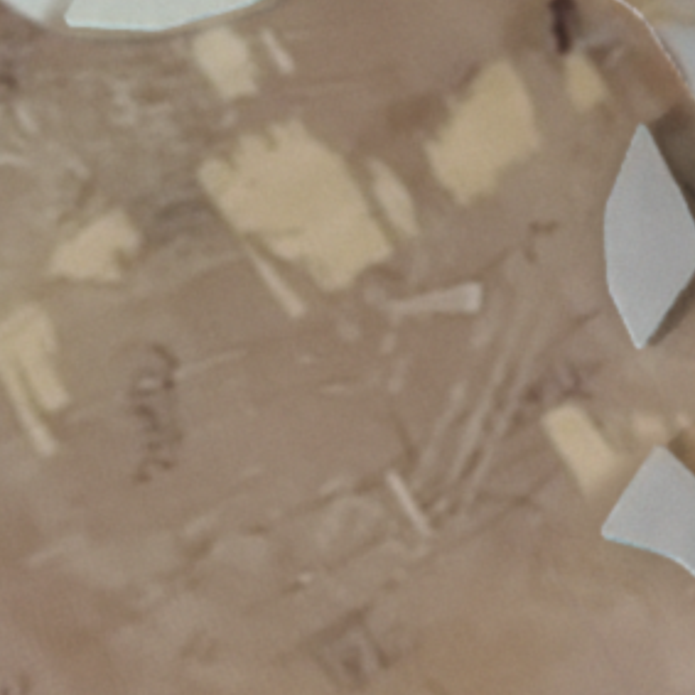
### Give me the depth of the point at <453, 224>.
I'd say 73.8 cm.

### What's the range from the camera to the point at <620, 671>?
Approximately 71.2 cm.

### what's the real distance the point at <620, 671> to the point at <182, 286>
They're about 10.5 cm apart.

### the depth at the point at <182, 286>?
Its depth is about 74.1 cm.

### What distance separates the point at <642, 271> from the camera?
The depth is 72.8 cm.

### Estimate the camera's range to the point at <477, 391>.
Around 72.9 cm.

